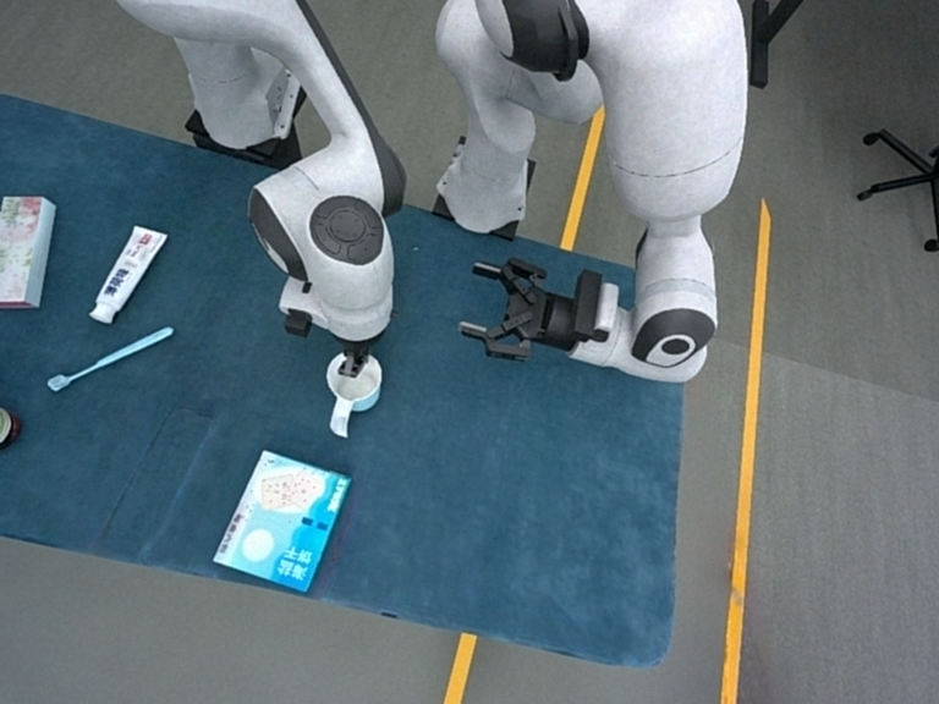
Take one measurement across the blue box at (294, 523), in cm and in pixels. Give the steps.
Real span ~ 13.8 cm
Opposite edges: (239, 502), (328, 537)
Apparent span = sqrt((328 - 239)**2 + (537 - 502)**2) = 96 px
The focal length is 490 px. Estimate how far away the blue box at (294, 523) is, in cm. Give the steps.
Distance = focal length * real span / apparent span = 490 * 13.8 / 96 = 70.4 cm
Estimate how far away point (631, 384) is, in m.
0.930
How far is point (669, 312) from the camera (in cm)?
58.0
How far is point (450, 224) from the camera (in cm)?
98.1
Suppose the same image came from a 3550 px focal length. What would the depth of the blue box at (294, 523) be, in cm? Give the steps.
Distance = focal length * real span / apparent span = 3550 * 13.8 / 96 = 510.3 cm
